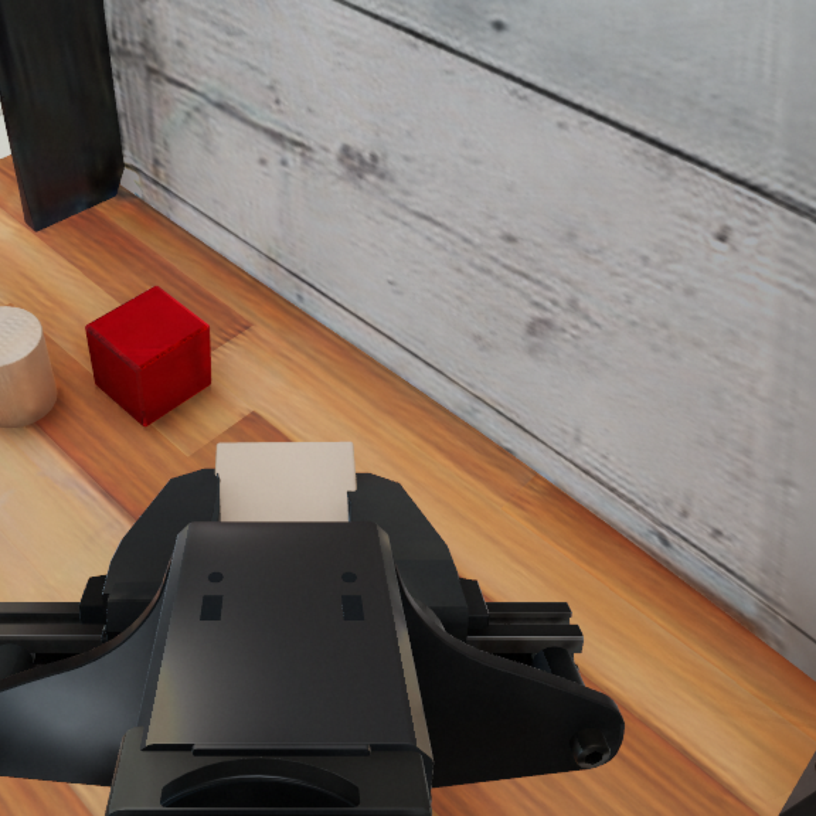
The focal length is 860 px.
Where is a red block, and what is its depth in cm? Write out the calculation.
Pixel: (142, 359)
Edge pixels: (120, 306), (183, 402)
Span in the image = sqrt((183 - 120)^2 + (402 - 306)^2) = 115 px
Actual span ≈ 3.9 cm
Depth = focal length * actual span / span in the image = 860 * 3.9 / 115 = 29.2 cm
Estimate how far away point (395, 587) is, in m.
0.106
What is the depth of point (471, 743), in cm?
12.8
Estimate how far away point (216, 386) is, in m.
0.309
